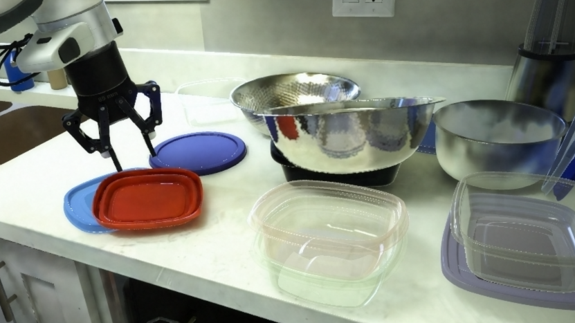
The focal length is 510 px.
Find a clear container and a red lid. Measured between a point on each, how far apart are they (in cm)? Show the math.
Clear container: at (513, 247), depth ≈ 60.4 cm
Red lid: at (162, 196), depth ≈ 82.4 cm
Offset in the image plane ≈ 44.8 cm
Depth offset = 82.4 − 60.4 = 22.0 cm
Straight-line distance = √(offset in the image plane² + depth offset²) = √(44.8² + 22.0²) = 49.9 cm
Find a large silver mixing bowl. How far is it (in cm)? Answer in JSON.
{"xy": [373, 148], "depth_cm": 69.0}
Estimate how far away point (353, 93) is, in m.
1.02
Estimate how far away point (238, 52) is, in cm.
122.9
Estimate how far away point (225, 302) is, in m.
0.65
